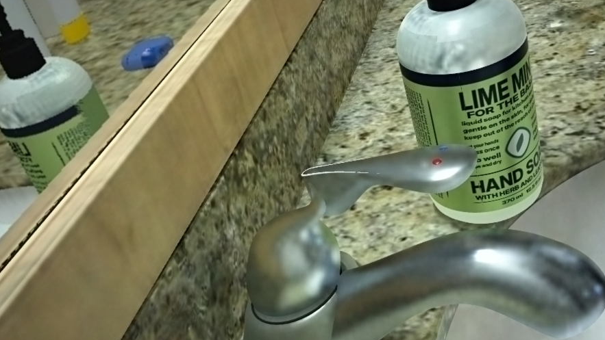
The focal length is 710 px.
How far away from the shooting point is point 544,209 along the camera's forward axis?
478mm

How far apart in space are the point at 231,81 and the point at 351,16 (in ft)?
0.84

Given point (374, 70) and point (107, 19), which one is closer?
point (107, 19)

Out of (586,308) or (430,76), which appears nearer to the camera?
(586,308)

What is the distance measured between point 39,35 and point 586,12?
0.47 meters

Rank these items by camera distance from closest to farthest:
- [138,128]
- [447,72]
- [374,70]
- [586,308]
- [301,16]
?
[586,308] → [138,128] → [447,72] → [301,16] → [374,70]

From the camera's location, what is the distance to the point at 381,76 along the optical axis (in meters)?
0.60

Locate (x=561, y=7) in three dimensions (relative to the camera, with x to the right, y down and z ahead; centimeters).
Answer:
(22.4, -14.1, 61.6)

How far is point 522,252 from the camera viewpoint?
0.895ft

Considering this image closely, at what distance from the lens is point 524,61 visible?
1.188 ft

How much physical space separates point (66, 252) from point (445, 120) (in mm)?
201

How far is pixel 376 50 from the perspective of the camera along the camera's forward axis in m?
0.65

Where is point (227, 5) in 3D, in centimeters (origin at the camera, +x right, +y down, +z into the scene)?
(-4.6, -10.1, 43.5)

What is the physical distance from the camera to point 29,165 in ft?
0.89

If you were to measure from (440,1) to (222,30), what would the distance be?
0.12 m

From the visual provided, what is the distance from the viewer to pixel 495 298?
0.28 m

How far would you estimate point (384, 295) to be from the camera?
297 mm
